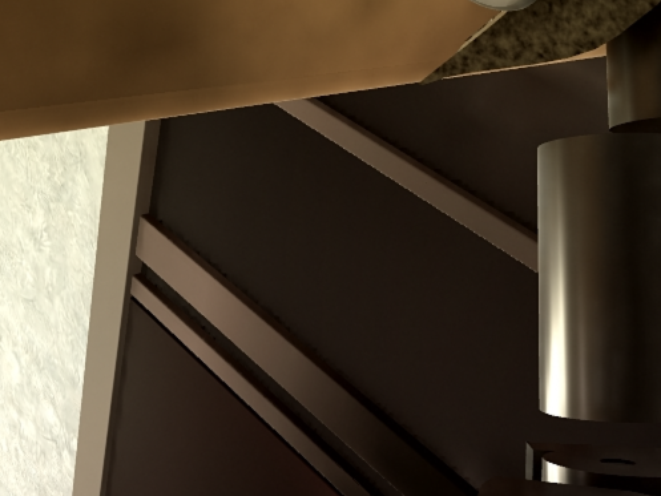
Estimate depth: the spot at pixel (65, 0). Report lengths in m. 0.101
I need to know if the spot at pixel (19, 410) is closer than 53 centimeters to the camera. no
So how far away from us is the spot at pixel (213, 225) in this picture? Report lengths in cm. 82.2
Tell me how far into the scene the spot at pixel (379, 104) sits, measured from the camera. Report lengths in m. 0.637
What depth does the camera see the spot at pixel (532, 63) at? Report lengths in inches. 3.6
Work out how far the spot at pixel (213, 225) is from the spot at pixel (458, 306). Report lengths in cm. 29.0
